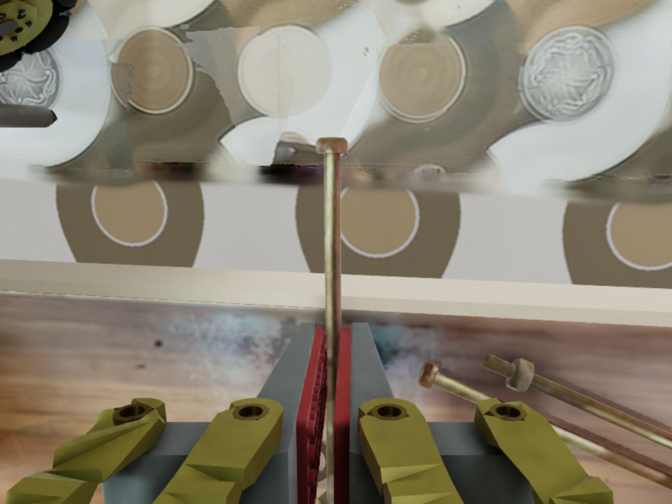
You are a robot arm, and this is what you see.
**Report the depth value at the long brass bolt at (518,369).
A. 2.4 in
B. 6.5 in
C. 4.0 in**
B

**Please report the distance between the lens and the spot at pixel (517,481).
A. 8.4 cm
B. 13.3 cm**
A

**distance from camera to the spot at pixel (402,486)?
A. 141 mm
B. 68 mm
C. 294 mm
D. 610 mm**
B

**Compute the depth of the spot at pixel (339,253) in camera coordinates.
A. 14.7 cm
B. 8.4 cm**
A

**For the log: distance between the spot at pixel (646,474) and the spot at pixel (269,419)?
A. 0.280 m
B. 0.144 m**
B

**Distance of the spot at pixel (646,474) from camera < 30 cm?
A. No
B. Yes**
B

